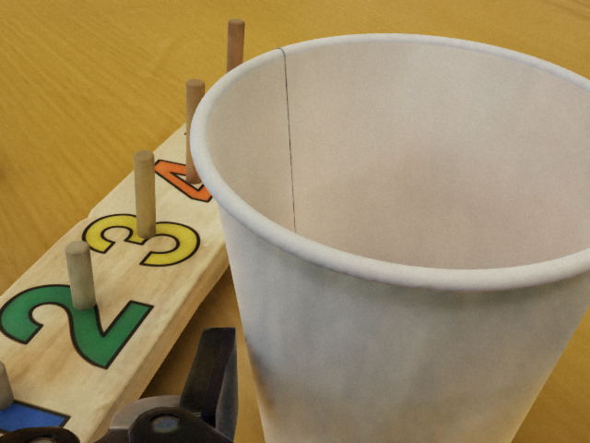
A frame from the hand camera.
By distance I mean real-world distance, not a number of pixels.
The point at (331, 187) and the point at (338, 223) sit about 1.2 centimetres from each other.
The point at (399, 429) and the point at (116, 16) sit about 40.6 centimetres from each other.
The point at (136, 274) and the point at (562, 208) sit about 13.1 centimetres from each other.
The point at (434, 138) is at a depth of 17.6 centimetres.
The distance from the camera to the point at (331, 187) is 18.2 centimetres.
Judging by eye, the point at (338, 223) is 18.9 centimetres from the camera.
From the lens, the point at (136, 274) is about 22.2 centimetres away.
